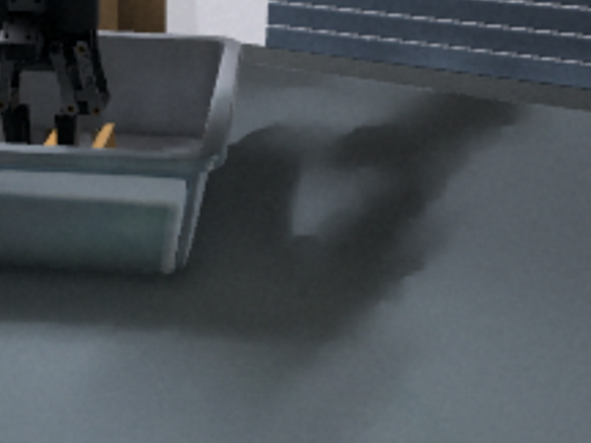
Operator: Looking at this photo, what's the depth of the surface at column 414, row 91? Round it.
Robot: 103 centimeters
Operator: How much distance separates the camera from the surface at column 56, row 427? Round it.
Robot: 46 centimeters
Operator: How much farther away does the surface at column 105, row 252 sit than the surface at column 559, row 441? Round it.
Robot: 12 centimeters
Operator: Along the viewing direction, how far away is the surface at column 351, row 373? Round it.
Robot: 53 centimeters
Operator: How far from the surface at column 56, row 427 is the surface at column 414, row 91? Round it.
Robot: 67 centimeters
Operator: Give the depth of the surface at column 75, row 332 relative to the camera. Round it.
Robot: 54 centimeters
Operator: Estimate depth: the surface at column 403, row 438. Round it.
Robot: 48 centimeters
